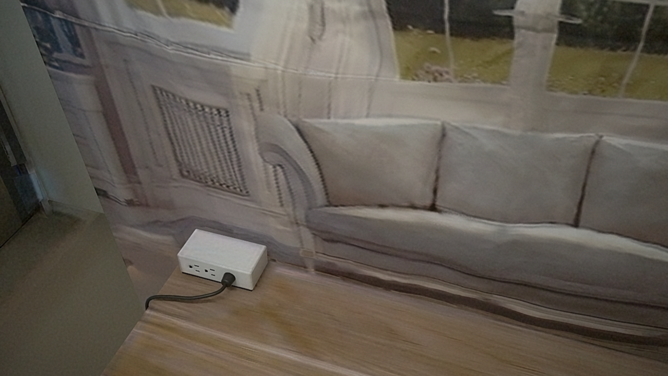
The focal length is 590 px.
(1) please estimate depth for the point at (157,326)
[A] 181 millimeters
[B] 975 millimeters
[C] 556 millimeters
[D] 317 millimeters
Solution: B
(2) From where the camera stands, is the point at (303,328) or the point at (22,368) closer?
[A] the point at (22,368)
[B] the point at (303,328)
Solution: B
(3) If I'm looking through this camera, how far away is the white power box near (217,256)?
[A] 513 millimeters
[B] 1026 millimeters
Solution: B
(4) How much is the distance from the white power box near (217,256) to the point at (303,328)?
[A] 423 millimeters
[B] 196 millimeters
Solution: B
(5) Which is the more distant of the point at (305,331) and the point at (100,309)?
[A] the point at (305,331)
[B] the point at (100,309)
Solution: B
